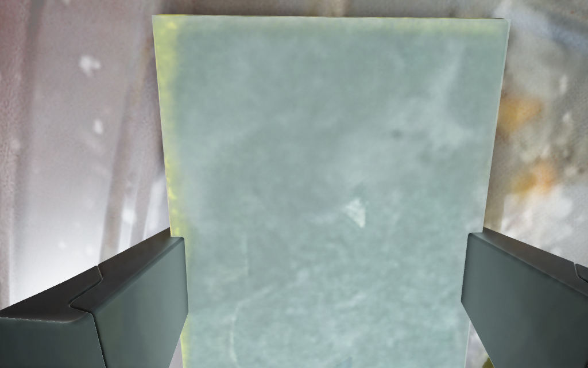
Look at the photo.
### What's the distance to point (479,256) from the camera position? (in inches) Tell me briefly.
From the lens, point (479,256) is about 3.5 in away.

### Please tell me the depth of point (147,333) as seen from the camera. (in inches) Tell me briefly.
The z-distance from the camera to point (147,333) is 3.0 in.

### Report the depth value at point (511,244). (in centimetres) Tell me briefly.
In this image, the depth of point (511,244) is roughly 8.6 cm.

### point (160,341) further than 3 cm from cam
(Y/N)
Y

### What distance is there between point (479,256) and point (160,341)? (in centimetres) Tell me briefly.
From point (479,256) to point (160,341) it is 7.4 cm.

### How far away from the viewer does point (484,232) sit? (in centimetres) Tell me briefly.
The camera sees point (484,232) at a depth of 9.4 cm.

